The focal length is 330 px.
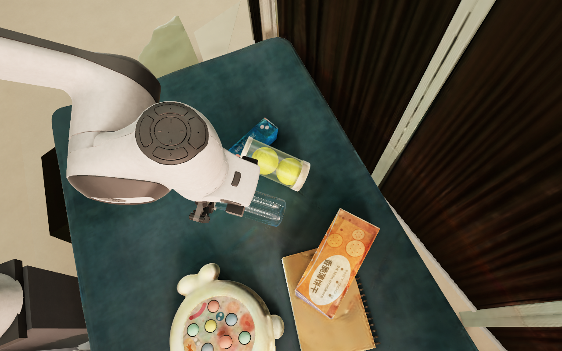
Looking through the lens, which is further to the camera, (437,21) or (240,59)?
(240,59)

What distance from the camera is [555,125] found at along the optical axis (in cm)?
61.8

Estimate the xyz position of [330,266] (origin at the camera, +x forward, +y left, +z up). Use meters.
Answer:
(0.664, -0.099, -0.182)

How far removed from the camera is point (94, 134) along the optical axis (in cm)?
36.3

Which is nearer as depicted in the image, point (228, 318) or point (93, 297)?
point (228, 318)

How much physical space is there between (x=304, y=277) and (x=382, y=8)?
2.071ft

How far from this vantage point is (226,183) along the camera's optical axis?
471mm

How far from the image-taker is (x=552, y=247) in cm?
76.8

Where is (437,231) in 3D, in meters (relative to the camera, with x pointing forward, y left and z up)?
(1.170, -0.554, -0.196)

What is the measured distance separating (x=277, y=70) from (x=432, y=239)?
838 millimetres

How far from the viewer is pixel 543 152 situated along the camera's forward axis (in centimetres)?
66.9

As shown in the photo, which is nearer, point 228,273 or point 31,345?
point 228,273

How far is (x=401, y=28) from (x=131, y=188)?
70.6 centimetres

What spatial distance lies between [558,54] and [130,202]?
2.320ft

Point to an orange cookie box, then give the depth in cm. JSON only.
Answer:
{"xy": [340, 267], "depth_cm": 66.2}

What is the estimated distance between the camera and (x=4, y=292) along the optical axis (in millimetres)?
670

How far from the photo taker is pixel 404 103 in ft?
3.116

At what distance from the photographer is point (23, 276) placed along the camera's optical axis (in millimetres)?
739
